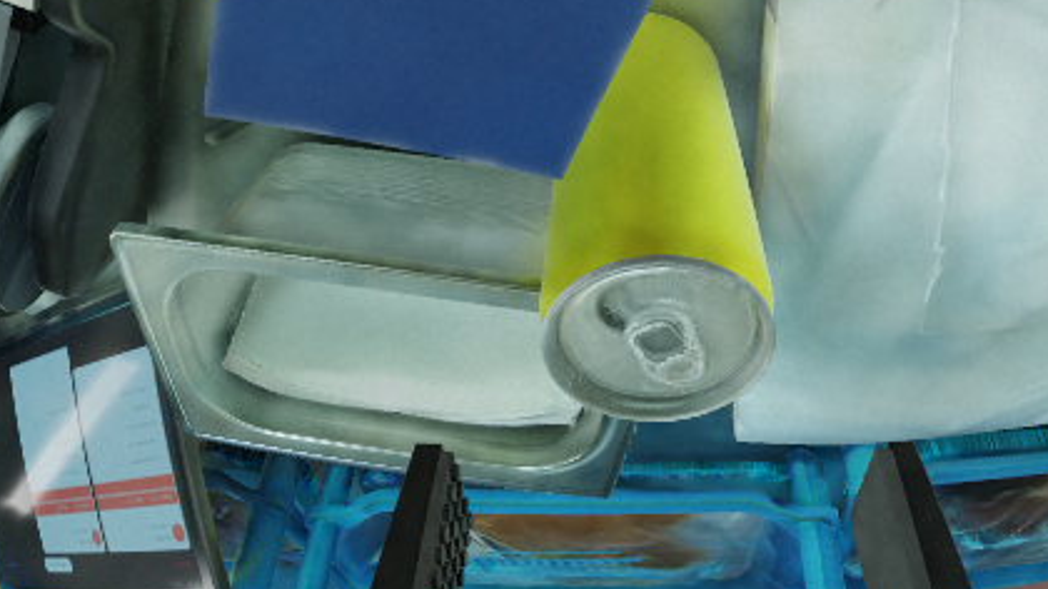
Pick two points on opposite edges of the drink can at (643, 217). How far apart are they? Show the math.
Physical size ≈ 4.8 cm
Edges: (548, 217), (756, 217)
Size in the image = 756 − 548 = 208 px
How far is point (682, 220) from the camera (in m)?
0.145
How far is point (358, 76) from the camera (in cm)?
7.2
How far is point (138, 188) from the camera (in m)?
0.257
